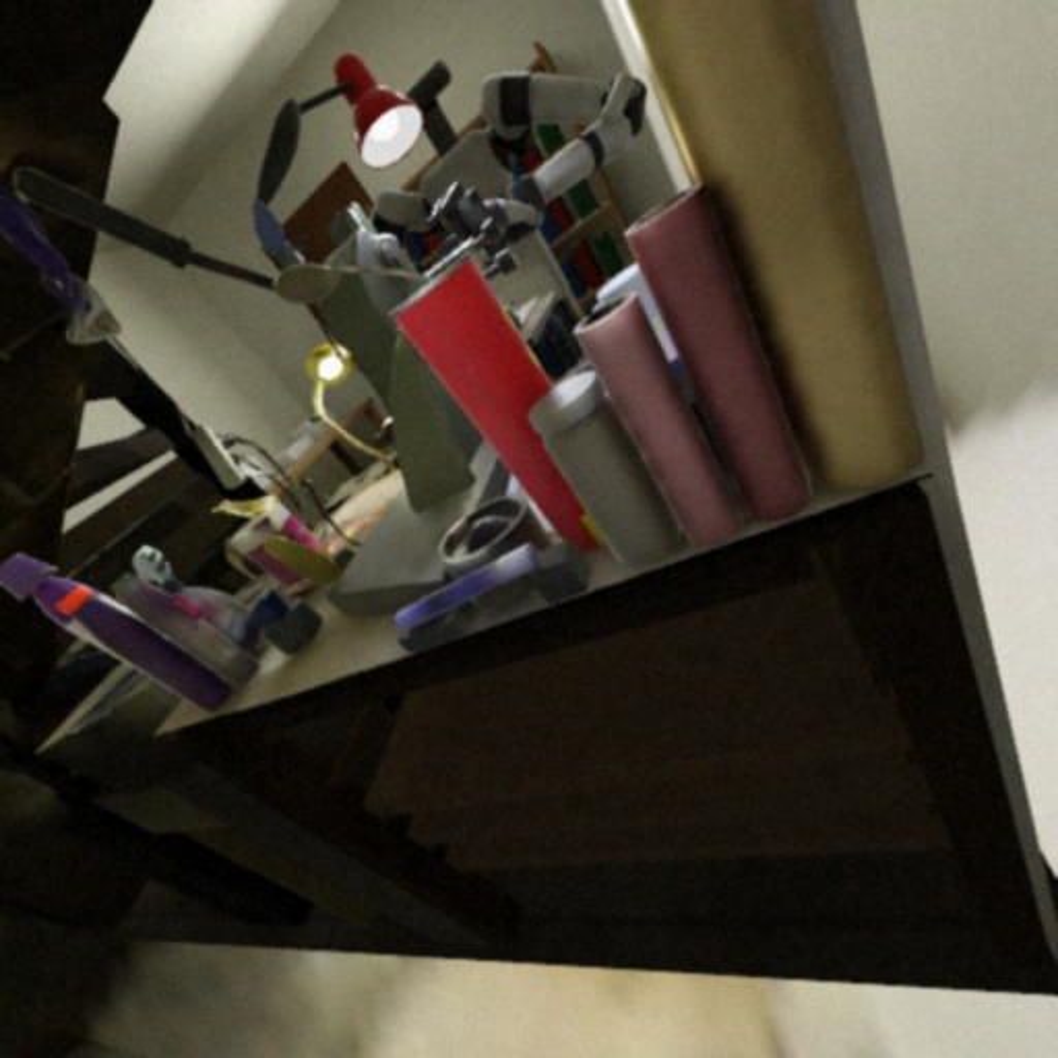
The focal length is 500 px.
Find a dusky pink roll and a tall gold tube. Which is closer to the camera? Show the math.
Dusky pink roll: at (616, 354), depth: about 27.5 cm
Tall gold tube: at (829, 286), depth: about 24.1 cm
Compare the depths: 24.1 < 27.5
Answer: tall gold tube
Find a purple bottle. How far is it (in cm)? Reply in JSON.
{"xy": [122, 635], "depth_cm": 58.8}
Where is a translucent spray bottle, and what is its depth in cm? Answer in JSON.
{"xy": [226, 662], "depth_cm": 64.7}
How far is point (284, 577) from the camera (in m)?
0.817
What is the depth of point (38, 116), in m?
0.762
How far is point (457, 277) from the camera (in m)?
0.323
